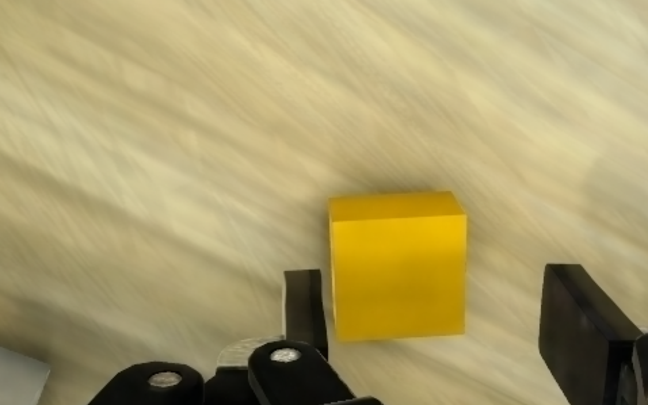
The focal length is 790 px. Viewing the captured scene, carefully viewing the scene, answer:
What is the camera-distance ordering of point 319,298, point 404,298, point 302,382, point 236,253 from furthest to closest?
point 236,253, point 404,298, point 319,298, point 302,382

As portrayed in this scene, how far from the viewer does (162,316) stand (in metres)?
0.218

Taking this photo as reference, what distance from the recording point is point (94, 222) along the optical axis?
20.9 cm

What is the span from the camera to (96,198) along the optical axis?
20.7cm

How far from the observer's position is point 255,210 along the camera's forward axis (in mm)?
210

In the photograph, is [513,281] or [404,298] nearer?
[404,298]

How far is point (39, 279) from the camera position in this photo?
0.700ft

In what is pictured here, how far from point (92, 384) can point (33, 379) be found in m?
0.018

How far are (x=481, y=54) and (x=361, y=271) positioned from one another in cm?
6.2

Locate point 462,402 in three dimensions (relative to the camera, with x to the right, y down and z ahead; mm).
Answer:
(41, 59, 230)

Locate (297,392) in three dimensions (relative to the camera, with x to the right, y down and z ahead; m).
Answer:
(-0.004, 0.027, 0.109)

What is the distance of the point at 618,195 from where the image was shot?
0.212m

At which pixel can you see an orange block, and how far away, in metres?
[410, 293], 0.192 metres

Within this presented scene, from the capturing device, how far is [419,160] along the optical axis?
0.680 feet

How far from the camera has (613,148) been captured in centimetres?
20.8

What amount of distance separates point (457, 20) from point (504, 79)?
0.019 m

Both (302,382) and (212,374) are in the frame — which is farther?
(212,374)

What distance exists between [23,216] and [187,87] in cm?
5.6
